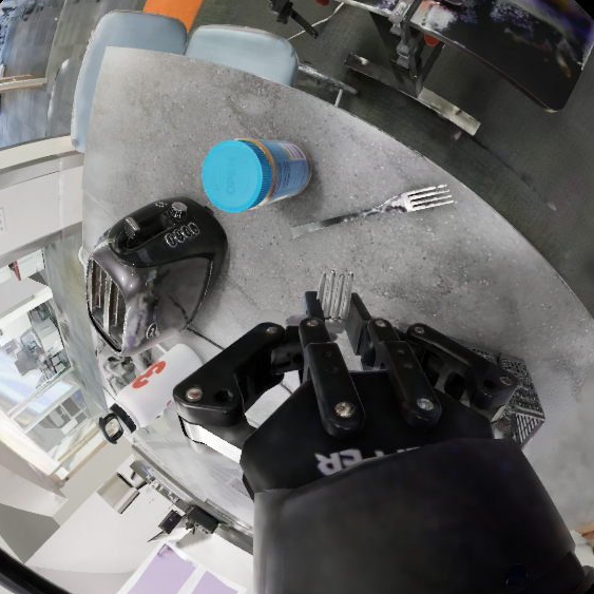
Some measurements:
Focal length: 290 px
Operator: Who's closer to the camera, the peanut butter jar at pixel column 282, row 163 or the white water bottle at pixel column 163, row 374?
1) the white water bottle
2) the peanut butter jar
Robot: 2
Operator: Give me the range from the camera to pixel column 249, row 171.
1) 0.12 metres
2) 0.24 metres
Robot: 2
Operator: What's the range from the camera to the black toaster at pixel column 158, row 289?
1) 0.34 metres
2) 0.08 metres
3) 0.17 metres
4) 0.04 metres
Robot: 1
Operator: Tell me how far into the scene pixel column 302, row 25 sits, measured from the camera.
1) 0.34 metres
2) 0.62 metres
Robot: 1
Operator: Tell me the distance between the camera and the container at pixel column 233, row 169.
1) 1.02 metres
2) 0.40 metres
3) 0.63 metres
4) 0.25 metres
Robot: 4
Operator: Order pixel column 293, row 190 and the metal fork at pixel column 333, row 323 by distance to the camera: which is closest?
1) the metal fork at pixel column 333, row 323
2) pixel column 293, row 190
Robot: 1
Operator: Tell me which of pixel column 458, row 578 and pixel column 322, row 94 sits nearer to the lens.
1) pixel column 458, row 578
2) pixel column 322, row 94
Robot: 1
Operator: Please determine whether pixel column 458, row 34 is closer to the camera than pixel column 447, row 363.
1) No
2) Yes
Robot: 1
